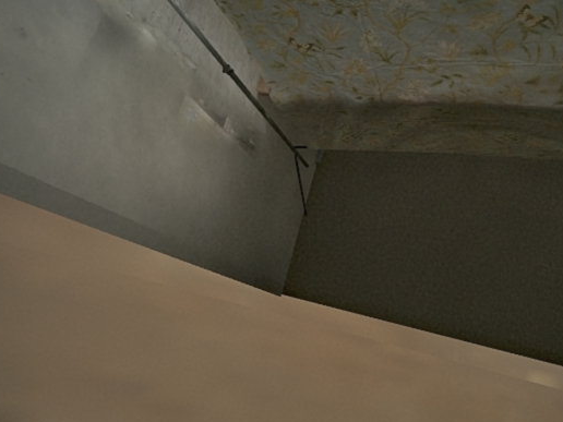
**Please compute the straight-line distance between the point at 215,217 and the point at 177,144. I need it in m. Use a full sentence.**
The vector from the point at 215,217 to the point at 177,144 has a length of 0.38 metres.

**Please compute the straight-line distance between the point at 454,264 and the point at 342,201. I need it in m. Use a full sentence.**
The vector from the point at 454,264 to the point at 342,201 has a length of 0.71 metres.

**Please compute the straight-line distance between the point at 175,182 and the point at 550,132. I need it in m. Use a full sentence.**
The vector from the point at 175,182 to the point at 550,132 has a length of 1.40 metres.

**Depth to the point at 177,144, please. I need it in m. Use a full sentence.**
The point at 177,144 appears at a camera distance of 1.46 metres.

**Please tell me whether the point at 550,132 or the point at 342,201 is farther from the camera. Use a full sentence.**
When the point at 550,132 and the point at 342,201 are compared by camera distance, the farther is the point at 342,201.

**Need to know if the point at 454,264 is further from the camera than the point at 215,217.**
Yes.

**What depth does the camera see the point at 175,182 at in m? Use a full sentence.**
The camera is separated from the point at 175,182 by 1.48 metres.

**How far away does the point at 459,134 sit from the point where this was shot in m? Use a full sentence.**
The camera is separated from the point at 459,134 by 1.74 metres.

